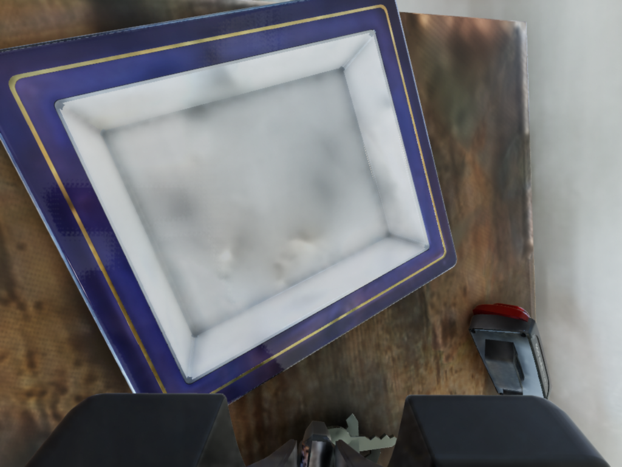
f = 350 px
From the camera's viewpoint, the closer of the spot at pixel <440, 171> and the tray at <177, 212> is the tray at <177, 212>.
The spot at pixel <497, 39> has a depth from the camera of 22.5 cm.
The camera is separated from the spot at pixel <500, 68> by 22.8 cm.
